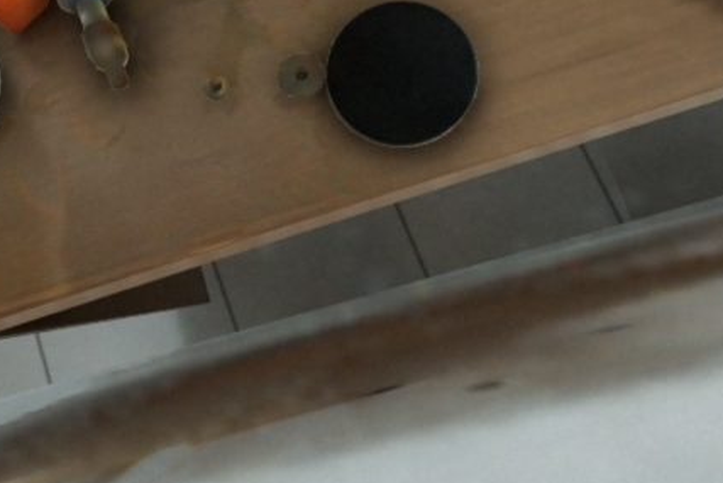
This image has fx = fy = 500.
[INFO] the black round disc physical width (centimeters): 3.9
